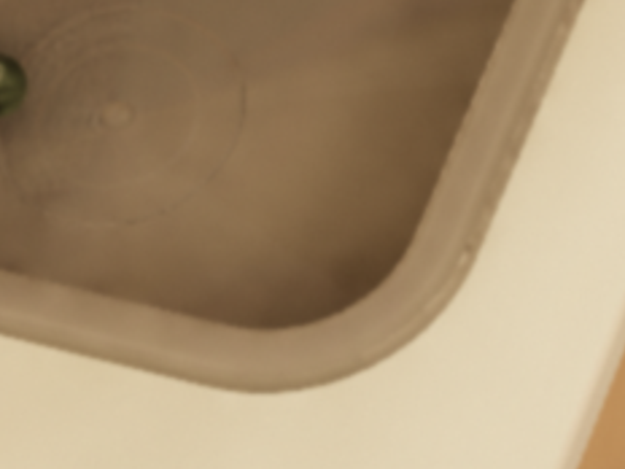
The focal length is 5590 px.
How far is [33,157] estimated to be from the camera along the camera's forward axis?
130.0 centimetres

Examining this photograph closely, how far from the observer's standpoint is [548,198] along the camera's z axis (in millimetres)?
1185

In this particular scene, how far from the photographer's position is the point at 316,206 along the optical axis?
1277 mm

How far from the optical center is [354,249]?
1.27 m

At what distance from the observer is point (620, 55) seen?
1200mm

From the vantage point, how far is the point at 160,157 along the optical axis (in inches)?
50.90

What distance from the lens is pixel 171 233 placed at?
128.1 centimetres

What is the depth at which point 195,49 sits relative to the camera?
4.288 ft
